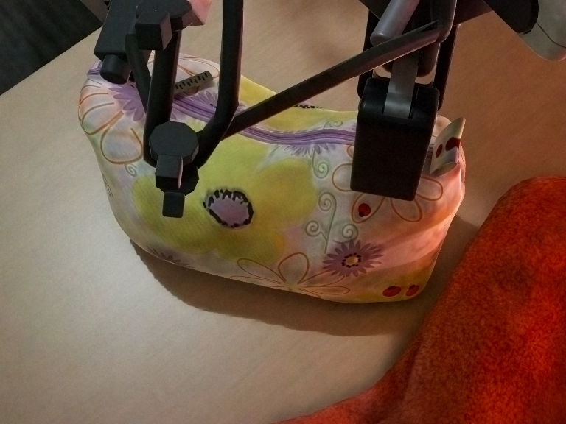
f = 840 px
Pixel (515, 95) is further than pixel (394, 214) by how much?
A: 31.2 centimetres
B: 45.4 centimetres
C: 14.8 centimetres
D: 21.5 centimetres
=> C
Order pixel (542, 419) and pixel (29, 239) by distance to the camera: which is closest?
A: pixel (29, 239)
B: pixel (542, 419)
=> B
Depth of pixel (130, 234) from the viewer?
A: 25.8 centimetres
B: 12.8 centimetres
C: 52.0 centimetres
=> C
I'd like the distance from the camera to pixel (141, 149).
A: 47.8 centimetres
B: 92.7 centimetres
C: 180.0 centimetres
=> A
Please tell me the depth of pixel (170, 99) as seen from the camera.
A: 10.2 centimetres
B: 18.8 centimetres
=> B
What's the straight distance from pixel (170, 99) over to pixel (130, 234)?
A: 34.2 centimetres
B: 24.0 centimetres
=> A
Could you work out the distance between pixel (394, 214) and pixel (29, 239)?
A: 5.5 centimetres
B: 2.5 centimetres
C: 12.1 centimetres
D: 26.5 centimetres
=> D
